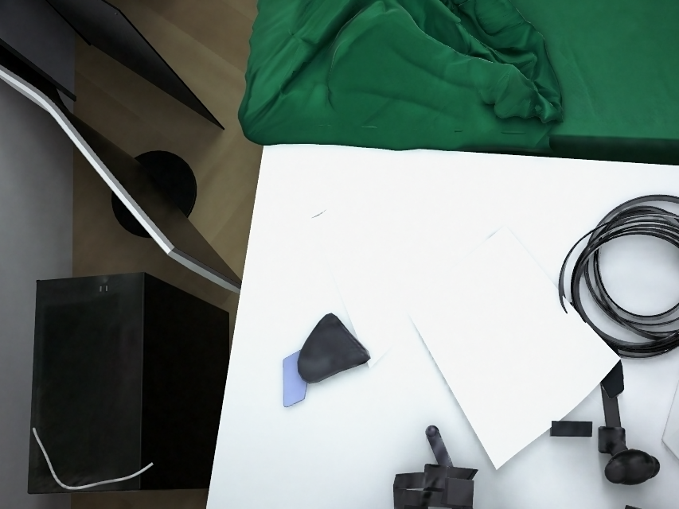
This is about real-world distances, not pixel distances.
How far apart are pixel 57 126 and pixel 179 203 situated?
36.1 cm

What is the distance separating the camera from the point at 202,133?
2.43 metres

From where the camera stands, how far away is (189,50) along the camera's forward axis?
2.48 m

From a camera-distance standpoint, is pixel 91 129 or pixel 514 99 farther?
pixel 91 129

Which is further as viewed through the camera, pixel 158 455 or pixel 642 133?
pixel 158 455

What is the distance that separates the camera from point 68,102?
250.0cm

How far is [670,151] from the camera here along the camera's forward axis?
57.82 inches

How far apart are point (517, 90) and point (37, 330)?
1.00 meters

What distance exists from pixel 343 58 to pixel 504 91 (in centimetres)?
25.5

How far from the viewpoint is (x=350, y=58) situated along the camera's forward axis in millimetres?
1522

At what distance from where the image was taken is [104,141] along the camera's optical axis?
2112 millimetres

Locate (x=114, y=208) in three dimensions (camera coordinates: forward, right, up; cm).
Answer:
(242.5, -54.8, 11.1)

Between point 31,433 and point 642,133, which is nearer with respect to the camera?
point 642,133

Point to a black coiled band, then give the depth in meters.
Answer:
[583,261], 1.368 meters

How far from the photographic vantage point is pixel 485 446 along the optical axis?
1.36 meters

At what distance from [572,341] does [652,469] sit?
204mm

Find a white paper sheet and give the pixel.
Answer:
[521,321]

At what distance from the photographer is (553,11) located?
4.930 ft

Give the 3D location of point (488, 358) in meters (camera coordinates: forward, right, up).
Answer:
(1.413, 0.213, -0.149)
